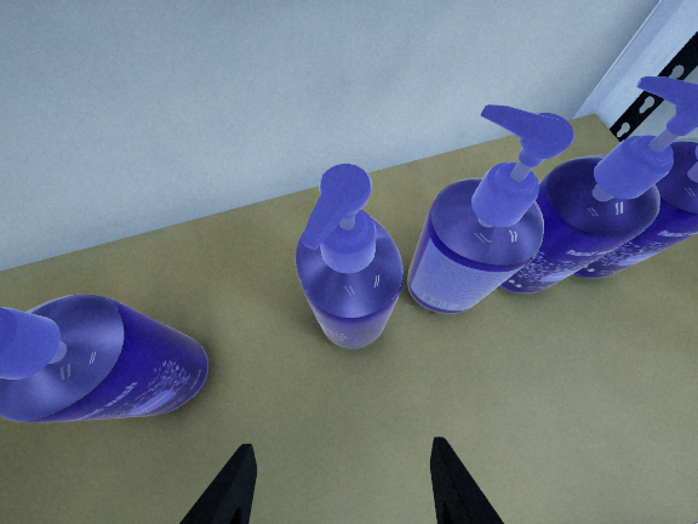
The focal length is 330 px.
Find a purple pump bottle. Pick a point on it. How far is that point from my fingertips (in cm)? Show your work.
Where the fingertips would meet: pixel (342, 451), depth ≈ 10.3 cm
Purple pump bottle: pixel (86, 364), depth ≈ 16.9 cm
Forward = object depth - fingertip depth = 16.9 - 10.3 = 6.6 cm
Right of the fingertips ≈ -13.4 cm
Down from the fingertips ≈ -0.7 cm
Straight-line distance = √(forward² + right² + down²) = √(6.6² + (-13.4)² + (-0.7)²) = 15.0 cm
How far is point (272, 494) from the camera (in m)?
0.260
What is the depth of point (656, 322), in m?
0.316
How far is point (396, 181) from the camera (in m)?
0.383
